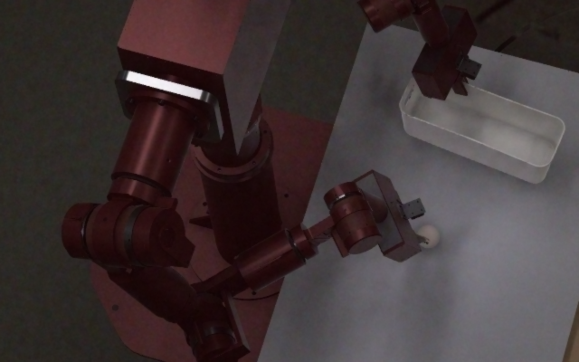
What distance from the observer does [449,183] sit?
3.678m

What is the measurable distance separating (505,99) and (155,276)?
78.4 centimetres

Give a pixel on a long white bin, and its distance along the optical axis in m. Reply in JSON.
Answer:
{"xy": [481, 121], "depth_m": 3.674}

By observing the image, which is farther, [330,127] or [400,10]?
[330,127]

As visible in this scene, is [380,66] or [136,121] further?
[380,66]

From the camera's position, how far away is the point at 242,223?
381.1cm

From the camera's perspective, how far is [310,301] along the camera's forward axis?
360.6cm

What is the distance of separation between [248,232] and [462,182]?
1.410 feet

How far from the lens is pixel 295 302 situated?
11.834 ft

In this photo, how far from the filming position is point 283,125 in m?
4.161

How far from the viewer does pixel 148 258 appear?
116.44 inches

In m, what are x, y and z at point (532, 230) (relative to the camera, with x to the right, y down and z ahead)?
(0.422, 0.086, 3.637)

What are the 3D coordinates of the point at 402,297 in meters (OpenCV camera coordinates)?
(0.194, 0.200, 3.602)

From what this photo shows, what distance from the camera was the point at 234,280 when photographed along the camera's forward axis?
3326mm

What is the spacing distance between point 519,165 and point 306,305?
438 mm

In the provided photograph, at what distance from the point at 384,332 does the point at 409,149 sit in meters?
0.343

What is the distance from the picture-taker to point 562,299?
3.586 meters

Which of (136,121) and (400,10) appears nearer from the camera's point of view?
(136,121)
